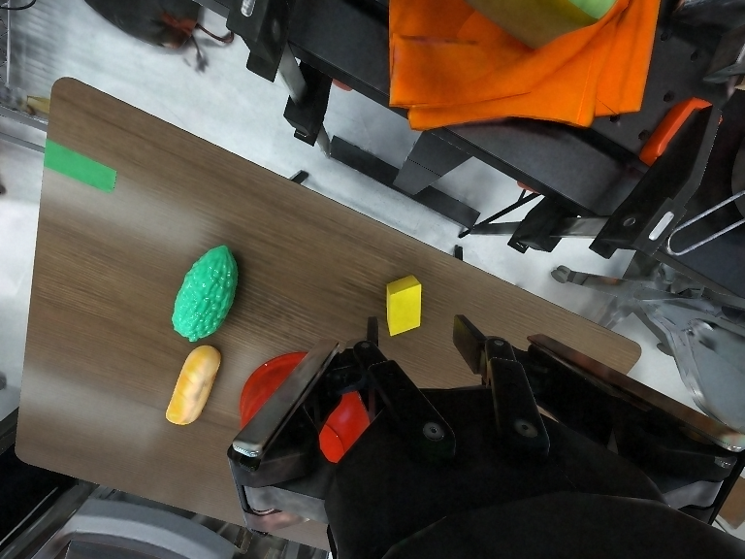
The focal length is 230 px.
(1) Would you need to slide right to line up with the yellow bread roll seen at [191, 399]? (yes/no)
Solution: no
(2) Align with the green bumpy oval toy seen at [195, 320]: left or right?
Solution: left
(3) If I want the fingers aimed exactly at the metal strainer seen at [737, 180], how do I shift them without going forward (inches)?
Solution: right 9.4 / up 4.0
(4) right shift needed to reach the spot at pixel [498, 331]? (yes/no)
Solution: yes
(5) how much to move the arm left or right and up or down so it lines up with the spot at pixel [710, 257]
Report lengths in inches.
Solution: right 9.9 / up 1.7
(6) How far must I push the gripper forward so the fingertips line up with the yellow block seen at [410, 296] (inches)? Just the number.
Solution: 1.4
(7) From the jaws, how far left or right is the spot at pixel [627, 137] (inches)?
Solution: right 5.8
